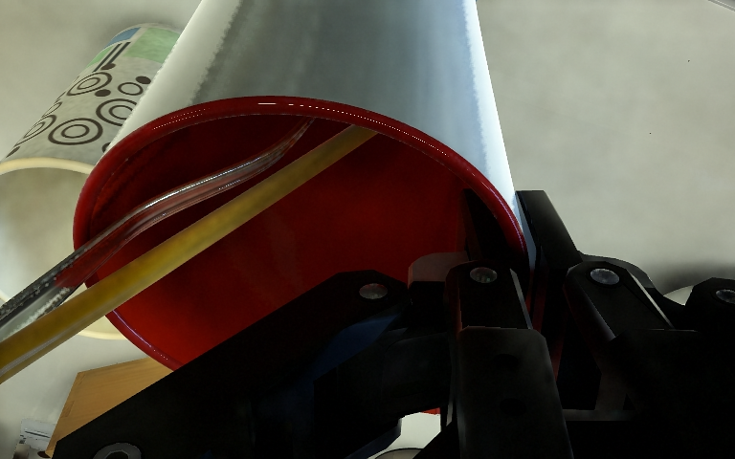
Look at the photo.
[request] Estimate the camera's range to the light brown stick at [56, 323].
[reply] 12.5 centimeters
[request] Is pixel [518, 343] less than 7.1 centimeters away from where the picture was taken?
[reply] no
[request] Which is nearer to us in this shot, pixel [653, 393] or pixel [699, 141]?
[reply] pixel [653, 393]
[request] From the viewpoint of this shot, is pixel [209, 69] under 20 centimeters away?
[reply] yes
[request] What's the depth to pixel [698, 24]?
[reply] 31.7 centimeters
